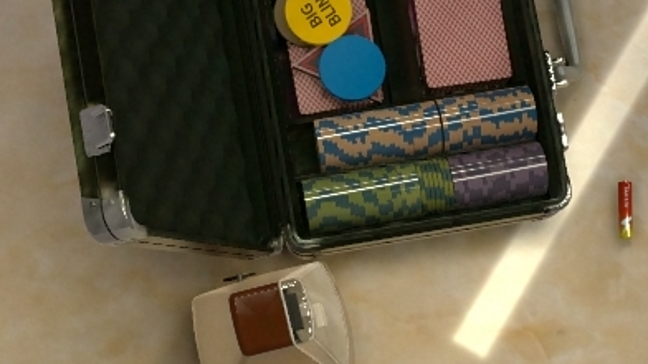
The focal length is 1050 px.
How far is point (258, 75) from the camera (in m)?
0.758
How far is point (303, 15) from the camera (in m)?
0.775
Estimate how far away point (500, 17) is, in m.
0.783
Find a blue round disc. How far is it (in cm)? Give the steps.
Location: (346, 67)
Endpoints: (352, 34), (352, 102)
Apparent size = 102 - 34 = 68 px
Real size: about 5.1 cm
Depth = focal length * real size / apparent size = 1050 * 5.1 / 68 = 78.8 cm
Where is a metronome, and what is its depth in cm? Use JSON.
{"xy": [230, 346], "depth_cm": 61.6}
